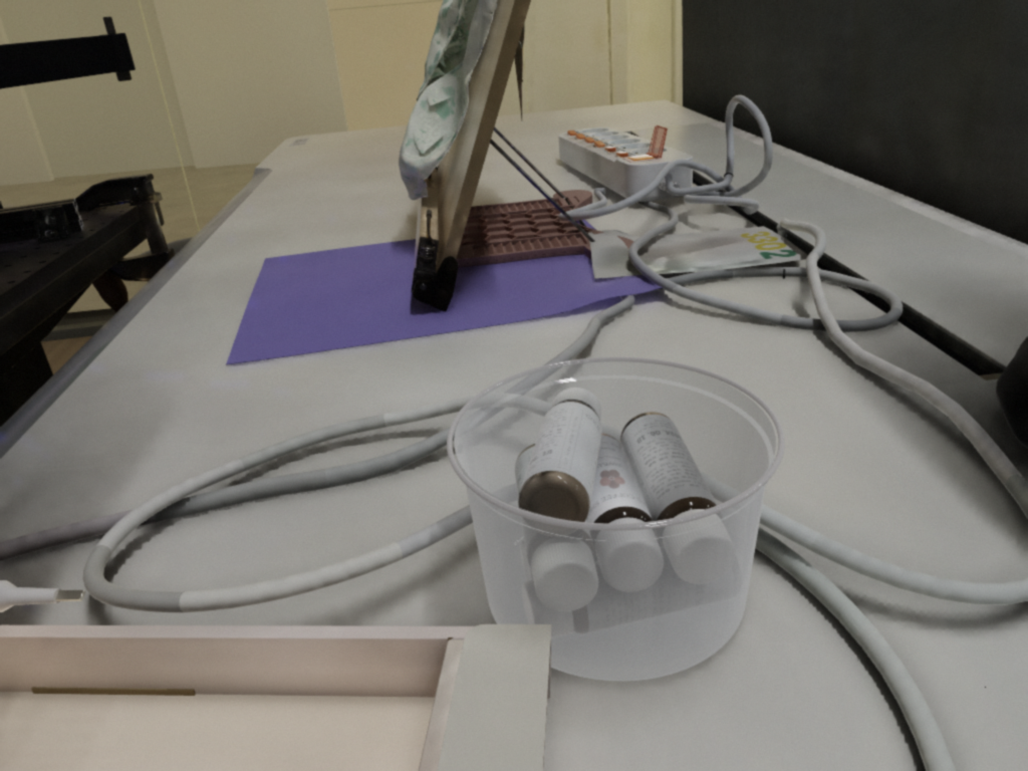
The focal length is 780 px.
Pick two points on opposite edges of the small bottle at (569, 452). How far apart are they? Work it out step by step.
True span: about 2.3 cm
Opposite edges: (535, 445), (597, 459)
Span in pixels = sqrt((597 - 535)^2 + (459 - 445)^2) = 64 px
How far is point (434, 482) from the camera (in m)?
0.386
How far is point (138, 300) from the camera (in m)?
0.693
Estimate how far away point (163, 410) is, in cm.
48.4
